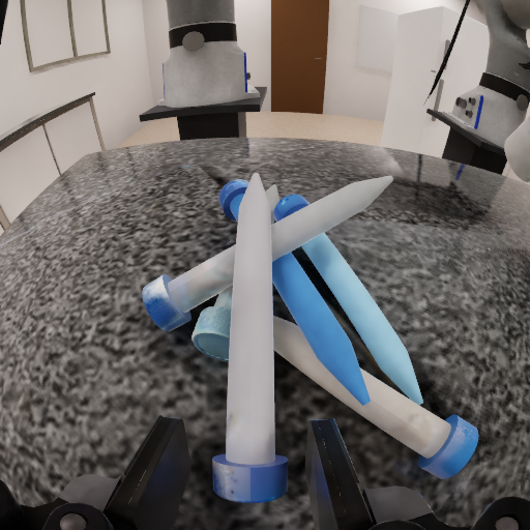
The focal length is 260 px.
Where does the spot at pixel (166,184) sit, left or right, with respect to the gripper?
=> Left
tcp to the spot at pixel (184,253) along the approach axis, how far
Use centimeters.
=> Around 8.0 centimeters
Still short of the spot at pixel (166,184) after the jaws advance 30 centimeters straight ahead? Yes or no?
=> No
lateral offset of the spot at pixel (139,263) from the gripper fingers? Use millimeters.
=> Left by 65 millimeters
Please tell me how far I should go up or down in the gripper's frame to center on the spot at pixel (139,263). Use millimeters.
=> Up by 51 millimeters
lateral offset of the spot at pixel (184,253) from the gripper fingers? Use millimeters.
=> Left by 39 millimeters
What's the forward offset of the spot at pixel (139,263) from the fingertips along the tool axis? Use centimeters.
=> Around 7.4 centimeters
